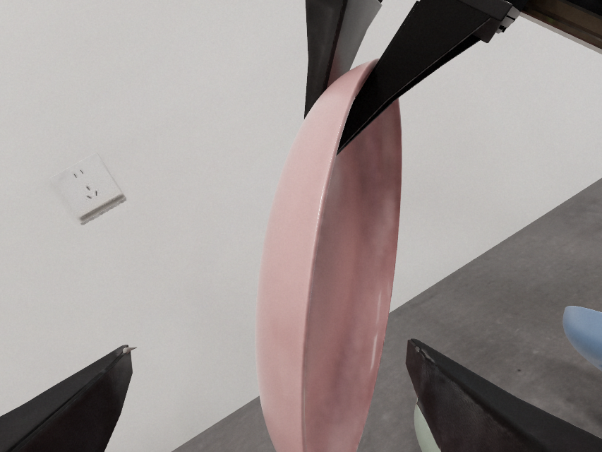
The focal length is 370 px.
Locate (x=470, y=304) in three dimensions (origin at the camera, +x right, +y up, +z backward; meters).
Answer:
(0.293, -0.135, -0.665)

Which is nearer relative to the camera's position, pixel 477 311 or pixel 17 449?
pixel 17 449

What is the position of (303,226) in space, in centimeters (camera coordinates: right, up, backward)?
(0.0, 0.0, -10.2)

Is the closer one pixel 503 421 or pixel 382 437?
pixel 503 421

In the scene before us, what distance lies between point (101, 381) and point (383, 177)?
211mm

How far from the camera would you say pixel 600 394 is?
417mm

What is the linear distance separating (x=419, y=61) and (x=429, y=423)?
11.6 centimetres

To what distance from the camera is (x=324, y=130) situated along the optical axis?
0.369 feet

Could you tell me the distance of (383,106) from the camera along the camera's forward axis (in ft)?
0.554

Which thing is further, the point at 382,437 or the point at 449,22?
the point at 382,437

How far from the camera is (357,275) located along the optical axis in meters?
0.269

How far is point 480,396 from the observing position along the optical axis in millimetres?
89

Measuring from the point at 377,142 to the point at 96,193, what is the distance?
0.545 m

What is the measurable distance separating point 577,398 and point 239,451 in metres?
0.473

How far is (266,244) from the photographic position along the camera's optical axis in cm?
11.4

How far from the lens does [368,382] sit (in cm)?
24.3

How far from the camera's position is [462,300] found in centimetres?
68.4
